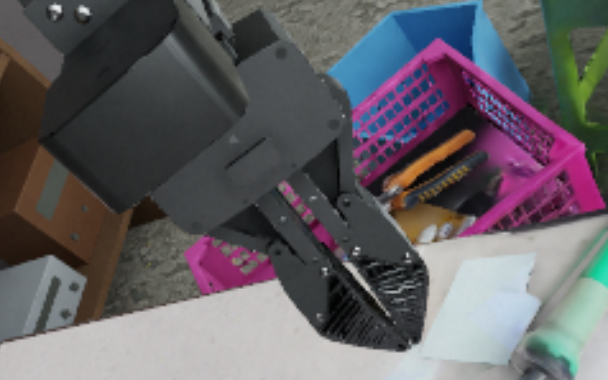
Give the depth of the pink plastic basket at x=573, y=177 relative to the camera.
Approx. 79.0 cm

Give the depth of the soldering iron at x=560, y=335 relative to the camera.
Approx. 39.3 cm

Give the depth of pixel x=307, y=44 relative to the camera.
Approx. 226.4 cm

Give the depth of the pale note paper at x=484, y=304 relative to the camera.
Approx. 45.7 cm

